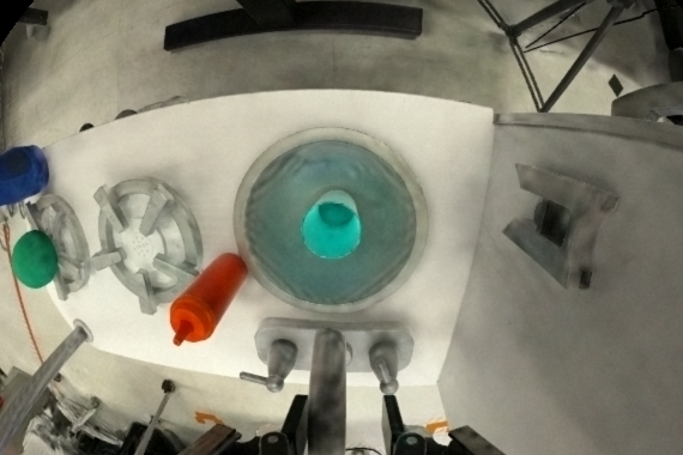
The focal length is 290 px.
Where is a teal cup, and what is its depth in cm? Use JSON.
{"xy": [327, 222], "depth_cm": 29.1}
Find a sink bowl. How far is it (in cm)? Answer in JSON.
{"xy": [285, 256], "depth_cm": 28.0}
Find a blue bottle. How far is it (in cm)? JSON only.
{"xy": [43, 174], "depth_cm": 17.6}
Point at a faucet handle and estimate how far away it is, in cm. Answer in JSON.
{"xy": [388, 361], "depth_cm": 25.0}
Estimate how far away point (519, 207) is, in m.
0.169
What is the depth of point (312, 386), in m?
0.135
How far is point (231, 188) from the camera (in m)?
0.215
